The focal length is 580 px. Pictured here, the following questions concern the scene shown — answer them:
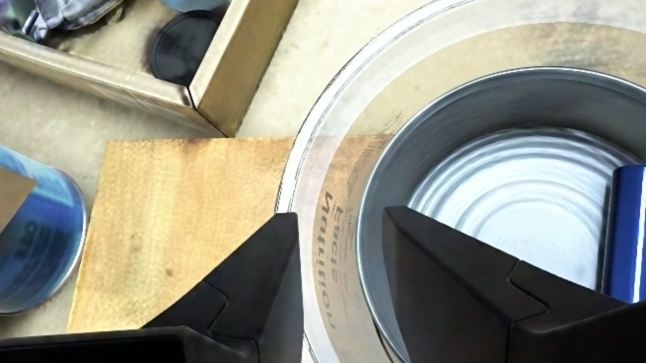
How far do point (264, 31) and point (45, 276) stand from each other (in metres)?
0.134

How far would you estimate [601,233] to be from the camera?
162 millimetres

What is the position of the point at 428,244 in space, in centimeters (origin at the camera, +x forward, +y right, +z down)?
(8.5, 1.5, 0.9)

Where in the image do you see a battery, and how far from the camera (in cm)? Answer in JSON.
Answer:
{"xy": [645, 185], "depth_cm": 14.8}

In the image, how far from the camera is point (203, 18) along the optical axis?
0.810 ft

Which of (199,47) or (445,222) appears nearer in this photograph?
(445,222)

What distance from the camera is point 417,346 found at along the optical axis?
0.090m

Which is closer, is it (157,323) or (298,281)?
(157,323)

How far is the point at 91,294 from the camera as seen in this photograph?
0.219 meters

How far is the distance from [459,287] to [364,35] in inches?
7.31

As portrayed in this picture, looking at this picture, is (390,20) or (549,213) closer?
(549,213)

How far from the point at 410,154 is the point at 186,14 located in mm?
134

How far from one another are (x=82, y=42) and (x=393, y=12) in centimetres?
15.0

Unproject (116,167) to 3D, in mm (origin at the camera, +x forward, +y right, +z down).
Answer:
(234, -84, -6)

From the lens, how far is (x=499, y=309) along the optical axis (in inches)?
2.46

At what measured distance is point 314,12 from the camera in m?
0.252

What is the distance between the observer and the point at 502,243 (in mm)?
170

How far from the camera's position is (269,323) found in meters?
0.065
